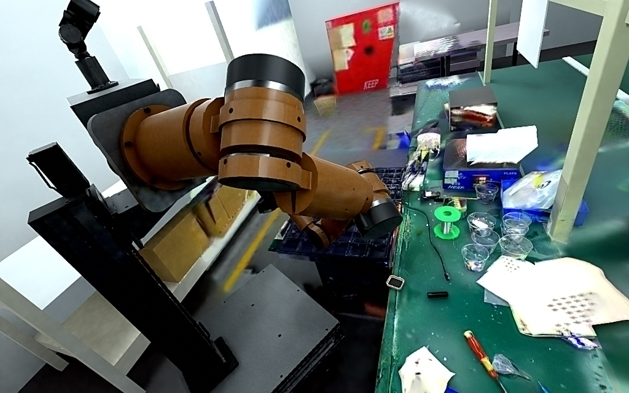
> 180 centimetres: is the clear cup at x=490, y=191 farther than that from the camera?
No
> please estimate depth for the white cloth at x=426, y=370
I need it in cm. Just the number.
61.6
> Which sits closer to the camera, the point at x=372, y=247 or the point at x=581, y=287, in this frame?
point at x=581, y=287
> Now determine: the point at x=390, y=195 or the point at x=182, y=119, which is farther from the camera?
point at x=390, y=195
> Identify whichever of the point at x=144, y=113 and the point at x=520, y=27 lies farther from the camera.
point at x=520, y=27
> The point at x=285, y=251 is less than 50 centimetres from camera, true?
No
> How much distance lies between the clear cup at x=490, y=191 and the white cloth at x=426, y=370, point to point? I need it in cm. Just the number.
68.2
